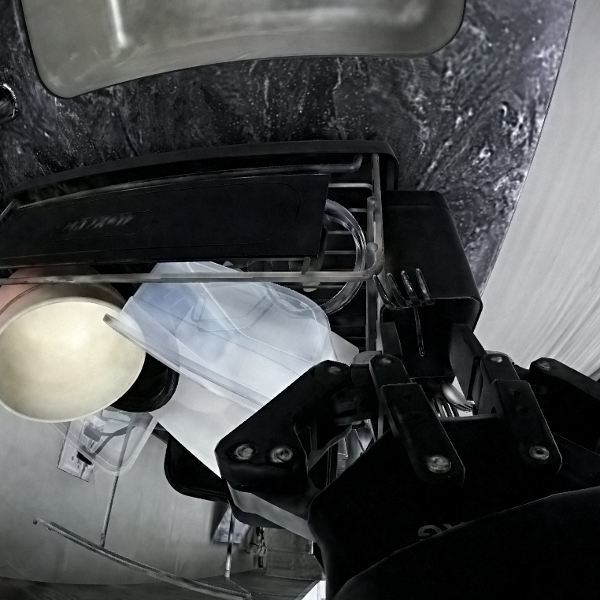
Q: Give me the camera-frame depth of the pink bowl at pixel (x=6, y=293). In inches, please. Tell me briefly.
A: Estimated at 8.3 inches.
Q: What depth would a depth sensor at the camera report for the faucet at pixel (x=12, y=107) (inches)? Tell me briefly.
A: Its depth is about 10.2 inches.
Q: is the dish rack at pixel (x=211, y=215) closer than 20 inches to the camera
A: Yes
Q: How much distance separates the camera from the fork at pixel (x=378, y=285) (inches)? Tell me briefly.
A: Maybe 6.3 inches.
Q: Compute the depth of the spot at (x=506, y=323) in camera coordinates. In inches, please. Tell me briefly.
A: Looks like 70.3 inches.
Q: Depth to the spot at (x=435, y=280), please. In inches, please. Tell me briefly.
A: Around 7.4 inches.
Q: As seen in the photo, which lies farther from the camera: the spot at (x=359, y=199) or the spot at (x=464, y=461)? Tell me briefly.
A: The spot at (x=359, y=199) is deeper.
